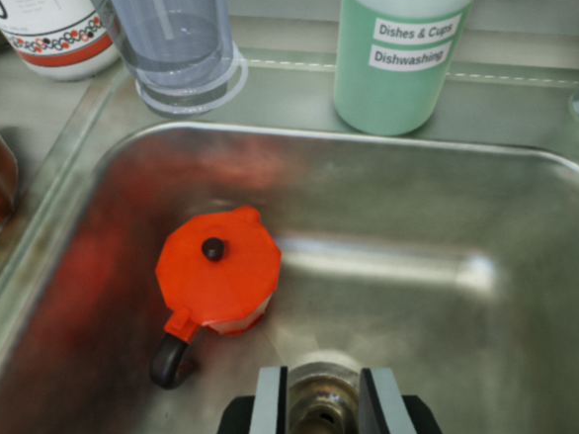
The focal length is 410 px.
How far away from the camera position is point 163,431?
35.9cm

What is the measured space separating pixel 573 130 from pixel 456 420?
260 millimetres

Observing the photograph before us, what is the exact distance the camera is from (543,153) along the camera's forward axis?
0.945ft

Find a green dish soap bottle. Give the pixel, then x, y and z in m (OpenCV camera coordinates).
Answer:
[407, 53], at (0.071, -0.097, 0.239)

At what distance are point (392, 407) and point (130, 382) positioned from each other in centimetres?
34.3

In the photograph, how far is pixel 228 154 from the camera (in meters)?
0.340

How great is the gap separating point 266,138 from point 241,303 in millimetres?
131

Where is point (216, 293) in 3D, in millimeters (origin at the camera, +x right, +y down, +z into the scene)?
(-57, 60, 323)

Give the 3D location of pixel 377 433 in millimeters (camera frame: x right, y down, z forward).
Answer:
(16, 40, 75)

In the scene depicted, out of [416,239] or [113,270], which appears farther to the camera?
[416,239]

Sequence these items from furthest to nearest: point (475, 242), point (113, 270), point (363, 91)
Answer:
point (475, 242) > point (113, 270) > point (363, 91)

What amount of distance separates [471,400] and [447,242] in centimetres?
14.8

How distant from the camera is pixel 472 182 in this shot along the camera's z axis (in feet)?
1.069

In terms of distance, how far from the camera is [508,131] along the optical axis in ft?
0.980

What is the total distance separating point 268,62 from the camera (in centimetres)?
34.9

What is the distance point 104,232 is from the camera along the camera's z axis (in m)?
0.307

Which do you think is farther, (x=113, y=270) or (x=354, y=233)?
(x=354, y=233)

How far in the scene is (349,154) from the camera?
0.319 m

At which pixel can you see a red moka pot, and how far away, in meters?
[227, 294], 0.323 meters
